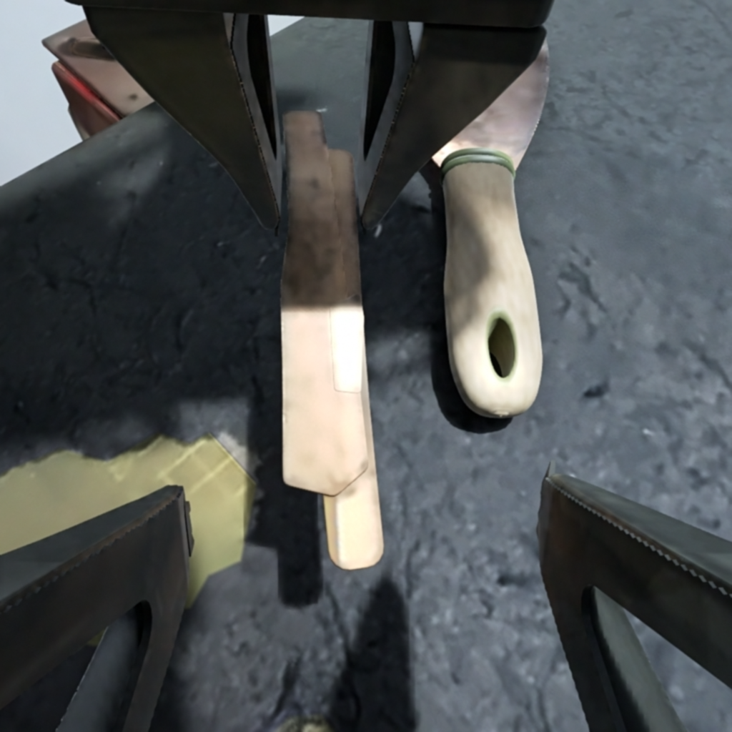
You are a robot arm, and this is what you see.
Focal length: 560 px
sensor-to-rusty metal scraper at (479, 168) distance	7.8 in
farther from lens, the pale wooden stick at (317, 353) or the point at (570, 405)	the point at (570, 405)
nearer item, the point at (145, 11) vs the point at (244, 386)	the point at (145, 11)
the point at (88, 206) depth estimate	8.4 in
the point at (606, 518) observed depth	2.6 in
